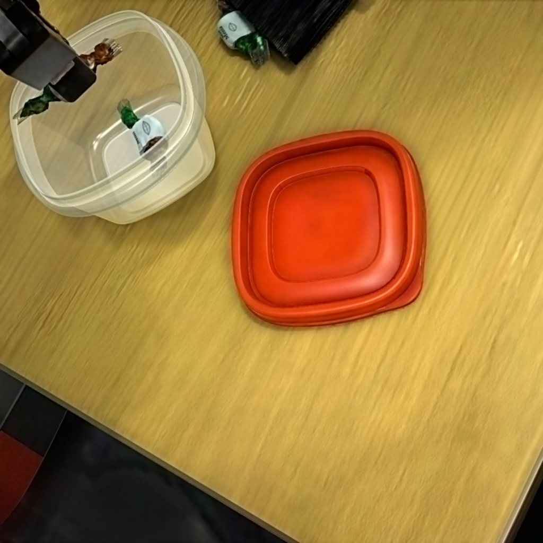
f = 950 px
How much is the distance from point [249, 262] to the red lunchbox lid at [307, 259]? Use cm. Number only. 3.7
The red lunchbox lid at [307, 259]: more than 29 cm from the lens or not? (yes/no) Yes
Okay, point [198, 524] versus point [217, 156]: which one's closer to the camera? point [217, 156]
